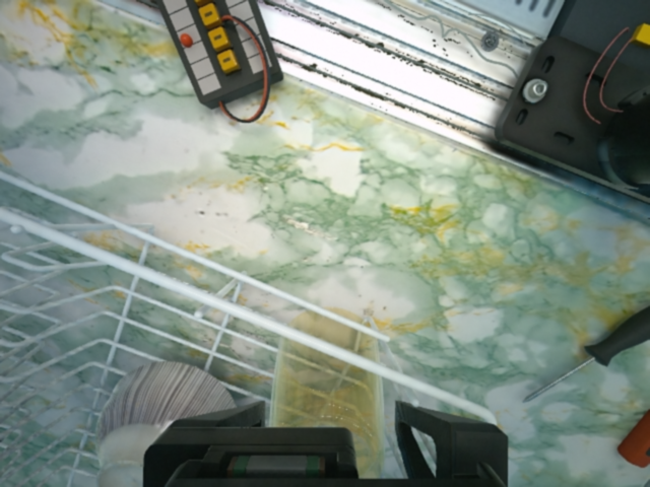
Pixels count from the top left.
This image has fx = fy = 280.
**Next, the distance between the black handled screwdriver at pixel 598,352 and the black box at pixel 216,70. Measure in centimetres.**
38.7

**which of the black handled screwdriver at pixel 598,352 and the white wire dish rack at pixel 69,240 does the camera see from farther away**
black handled screwdriver

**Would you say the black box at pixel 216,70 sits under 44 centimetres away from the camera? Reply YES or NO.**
YES

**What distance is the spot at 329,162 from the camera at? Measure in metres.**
0.225

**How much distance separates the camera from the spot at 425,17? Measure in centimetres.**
19.9

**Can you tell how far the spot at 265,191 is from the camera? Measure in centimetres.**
23.0

